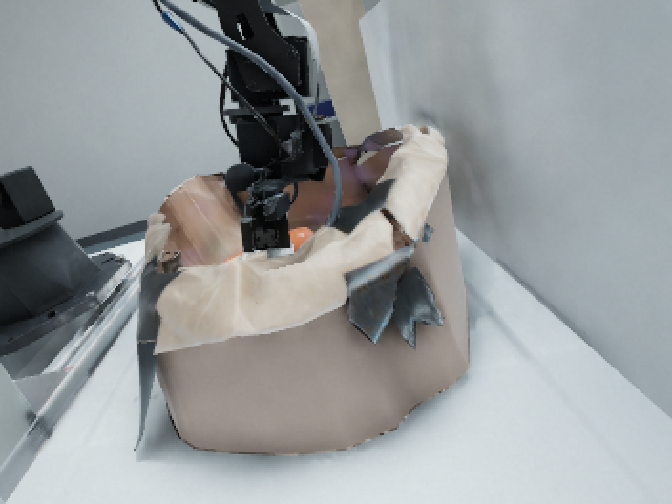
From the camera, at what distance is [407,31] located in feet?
0.919

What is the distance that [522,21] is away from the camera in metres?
0.150

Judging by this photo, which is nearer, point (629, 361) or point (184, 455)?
point (629, 361)

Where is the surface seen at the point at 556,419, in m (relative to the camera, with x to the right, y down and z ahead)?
(0.086, 0.064, 0.166)

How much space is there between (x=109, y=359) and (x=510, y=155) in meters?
0.303

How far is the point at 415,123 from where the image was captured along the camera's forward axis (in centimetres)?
33.9

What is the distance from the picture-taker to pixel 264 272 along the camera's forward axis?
170 mm

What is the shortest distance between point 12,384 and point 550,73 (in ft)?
1.004

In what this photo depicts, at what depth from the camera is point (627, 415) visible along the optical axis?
160 millimetres

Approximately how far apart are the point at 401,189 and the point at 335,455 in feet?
0.402

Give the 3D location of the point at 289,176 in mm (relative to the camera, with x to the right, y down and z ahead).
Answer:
(-32, -50, 223)

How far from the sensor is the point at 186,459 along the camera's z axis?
7.41 inches

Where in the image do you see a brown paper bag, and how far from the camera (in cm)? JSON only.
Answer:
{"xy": [356, 363], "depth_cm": 16.5}

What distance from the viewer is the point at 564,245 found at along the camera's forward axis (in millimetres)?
180

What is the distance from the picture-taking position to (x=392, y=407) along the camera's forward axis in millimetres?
176

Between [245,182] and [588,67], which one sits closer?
[588,67]

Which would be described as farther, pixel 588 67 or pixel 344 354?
pixel 344 354

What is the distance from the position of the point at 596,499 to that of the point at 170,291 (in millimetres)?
181
